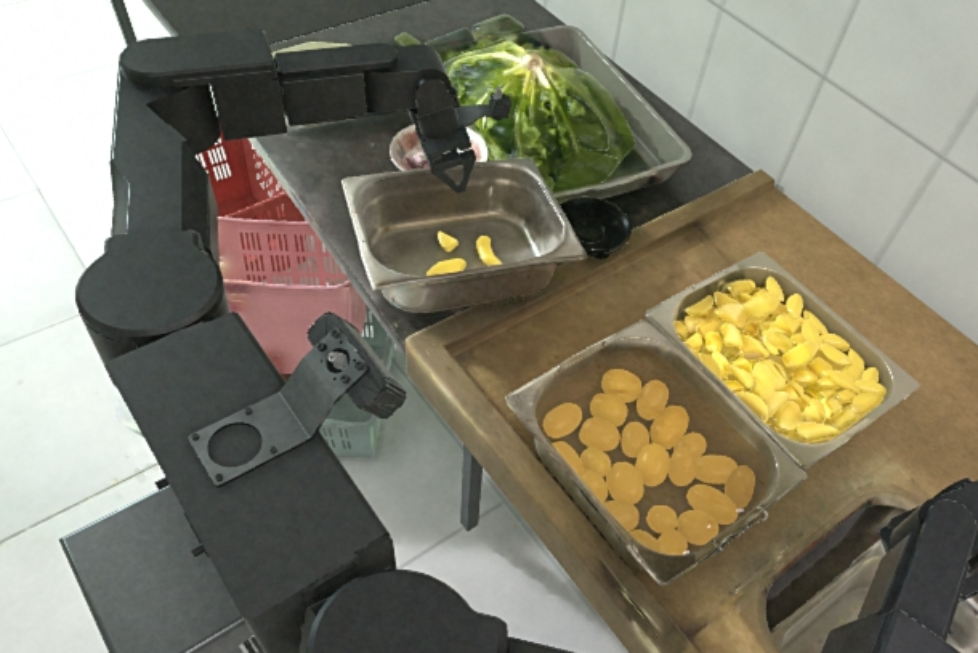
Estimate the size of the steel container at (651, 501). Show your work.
Physical size ≈ 33.0 cm
Edge pixels: (578, 353), (734, 540)
Size in pixels = √((734 − 578)² + (540 − 353)²) = 244 px
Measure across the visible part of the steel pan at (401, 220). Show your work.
Physical size ≈ 33.1 cm
Edge pixels: (359, 250), (565, 215)
Size in pixels = √((565 − 359)² + (250 − 215)²) = 209 px
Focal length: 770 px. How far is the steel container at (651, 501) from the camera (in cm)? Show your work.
Depth = focal length × physical size / size in pixels = 770 × 33.0 / 244 = 104.1 cm
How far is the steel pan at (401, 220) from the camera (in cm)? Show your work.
Depth = focal length × physical size / size in pixels = 770 × 33.1 / 209 = 121.9 cm
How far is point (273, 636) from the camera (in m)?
0.554
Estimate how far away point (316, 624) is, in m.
0.511
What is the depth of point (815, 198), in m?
1.459
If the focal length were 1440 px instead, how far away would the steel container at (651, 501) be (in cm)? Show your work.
Depth = focal length × physical size / size in pixels = 1440 × 33.0 / 244 = 194.8 cm
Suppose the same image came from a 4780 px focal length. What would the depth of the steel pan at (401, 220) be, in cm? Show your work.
Depth = focal length × physical size / size in pixels = 4780 × 33.1 / 209 = 757.0 cm
